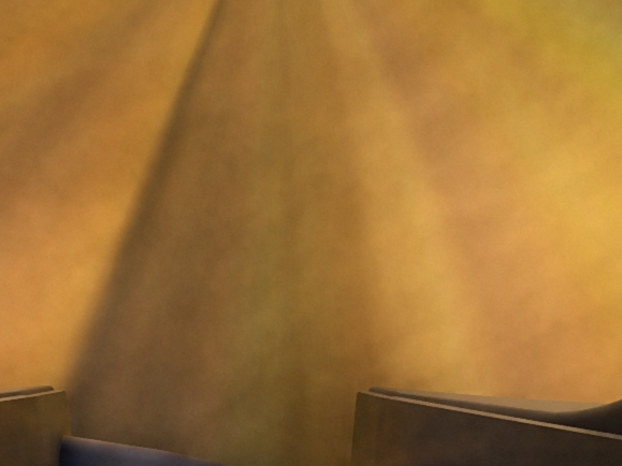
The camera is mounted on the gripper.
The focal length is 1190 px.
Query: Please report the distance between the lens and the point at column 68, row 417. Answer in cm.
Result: 11.7 cm
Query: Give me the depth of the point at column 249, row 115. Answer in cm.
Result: 15.1 cm
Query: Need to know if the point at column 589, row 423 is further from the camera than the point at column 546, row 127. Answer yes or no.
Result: No
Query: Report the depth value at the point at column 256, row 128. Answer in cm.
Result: 15.1 cm
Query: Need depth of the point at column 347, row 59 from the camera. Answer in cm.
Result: 15.2 cm
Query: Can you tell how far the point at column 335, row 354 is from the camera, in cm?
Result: 14.5 cm
